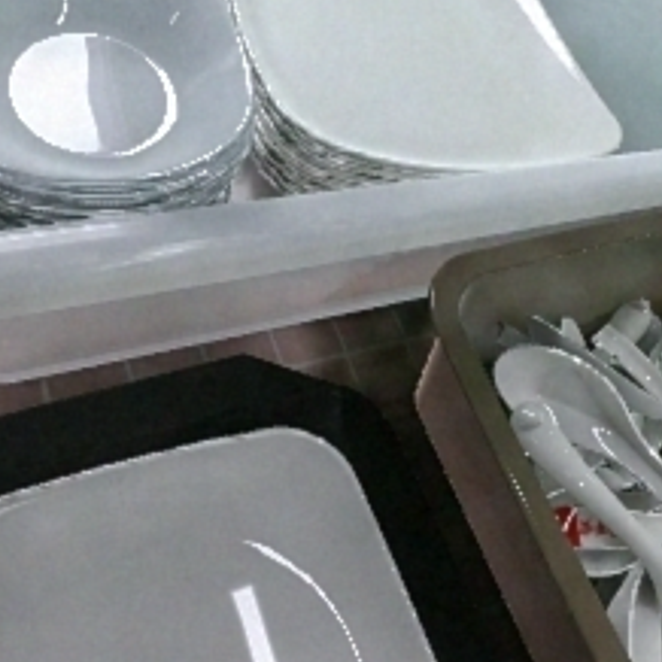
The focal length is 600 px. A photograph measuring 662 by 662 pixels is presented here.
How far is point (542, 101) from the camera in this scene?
1.367ft

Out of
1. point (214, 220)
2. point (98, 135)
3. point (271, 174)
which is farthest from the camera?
point (271, 174)

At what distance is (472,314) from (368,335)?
69mm

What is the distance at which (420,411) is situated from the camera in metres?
0.337

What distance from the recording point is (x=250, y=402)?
28.0 cm

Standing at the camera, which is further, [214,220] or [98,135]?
[98,135]

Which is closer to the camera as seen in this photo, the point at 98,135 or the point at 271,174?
the point at 98,135

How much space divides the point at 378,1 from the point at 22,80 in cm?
26.6

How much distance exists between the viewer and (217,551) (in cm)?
26.3

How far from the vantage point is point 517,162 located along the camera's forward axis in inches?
14.53

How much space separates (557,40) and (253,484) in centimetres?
37.3

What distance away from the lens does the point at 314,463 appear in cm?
28.0

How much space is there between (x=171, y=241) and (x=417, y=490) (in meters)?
0.192

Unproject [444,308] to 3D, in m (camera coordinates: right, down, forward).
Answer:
(0.046, -0.011, 0.263)

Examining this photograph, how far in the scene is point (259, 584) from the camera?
0.263 m

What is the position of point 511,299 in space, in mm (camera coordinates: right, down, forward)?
(87, -17, 313)

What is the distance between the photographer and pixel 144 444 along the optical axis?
0.257 meters

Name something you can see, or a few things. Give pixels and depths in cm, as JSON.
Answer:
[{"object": "white spoon", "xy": [575, 399], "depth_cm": 29.0}, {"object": "dish", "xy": [74, 104], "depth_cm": 24.0}]
